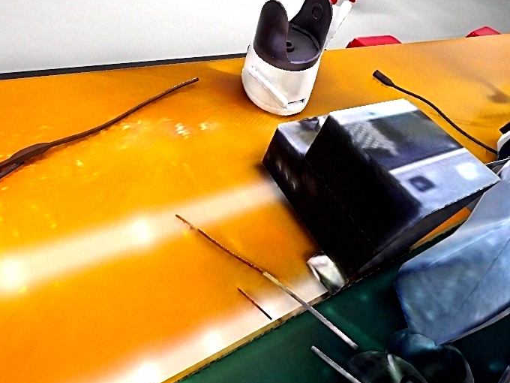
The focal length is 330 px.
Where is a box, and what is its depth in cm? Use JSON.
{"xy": [380, 210], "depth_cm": 29.8}
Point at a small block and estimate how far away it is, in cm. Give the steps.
Pixel: (334, 273)
Edge pixels: (318, 279), (335, 265)
Span in the image = √((335 − 318)² + (279 − 265)²) = 22 px
Physical span ≈ 2.5 cm
Distance = focal length × physical span / span in the image = 330 × 2.5 / 22 = 37.5 cm
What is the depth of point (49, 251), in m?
0.315
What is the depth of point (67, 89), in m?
0.462
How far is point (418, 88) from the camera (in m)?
0.699
